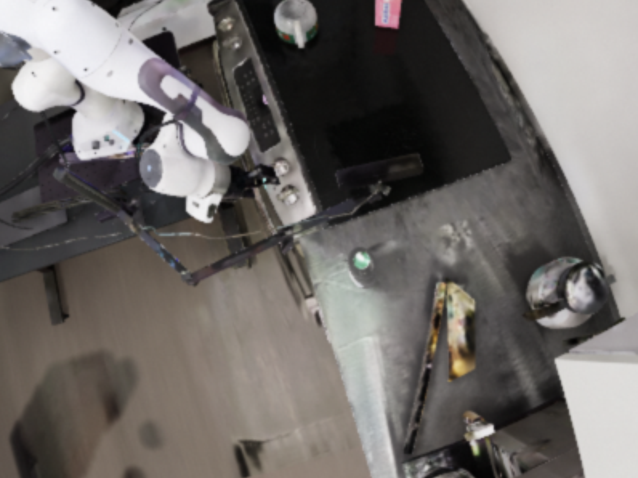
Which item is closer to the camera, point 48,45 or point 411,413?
point 48,45

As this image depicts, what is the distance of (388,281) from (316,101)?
0.501m

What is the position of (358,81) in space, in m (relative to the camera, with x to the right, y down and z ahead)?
(0.112, -0.420, 1.239)

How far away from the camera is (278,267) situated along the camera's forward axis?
82.32 inches

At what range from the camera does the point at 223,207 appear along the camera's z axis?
80.36 inches

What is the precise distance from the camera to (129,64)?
2.100ft

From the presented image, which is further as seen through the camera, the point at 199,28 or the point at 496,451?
the point at 199,28

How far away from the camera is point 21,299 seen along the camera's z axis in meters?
2.127

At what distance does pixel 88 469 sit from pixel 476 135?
2163 millimetres

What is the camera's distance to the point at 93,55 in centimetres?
59.8

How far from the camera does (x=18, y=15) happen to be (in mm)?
539

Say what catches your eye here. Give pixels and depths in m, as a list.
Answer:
- long thin strip (412, 438): 1.035 m
- steel coffee carafe (560, 294): 0.970 m

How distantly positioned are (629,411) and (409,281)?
0.740 metres

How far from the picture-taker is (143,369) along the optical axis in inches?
79.84

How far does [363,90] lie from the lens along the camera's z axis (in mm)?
1233

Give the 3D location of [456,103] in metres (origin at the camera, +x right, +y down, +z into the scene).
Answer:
(0.371, -0.352, 1.210)

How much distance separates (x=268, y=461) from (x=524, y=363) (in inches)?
50.42
